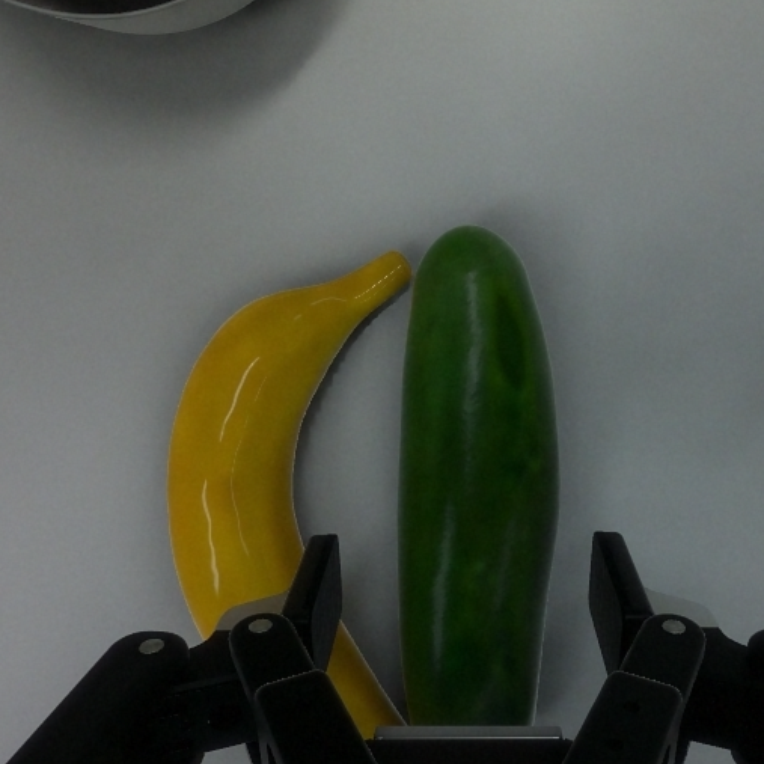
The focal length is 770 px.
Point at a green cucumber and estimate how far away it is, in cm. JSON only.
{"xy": [464, 458], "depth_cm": 20.6}
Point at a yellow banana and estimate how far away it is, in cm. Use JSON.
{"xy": [258, 553], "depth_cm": 22.1}
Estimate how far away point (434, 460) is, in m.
0.21
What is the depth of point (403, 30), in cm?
21.8
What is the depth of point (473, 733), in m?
0.12
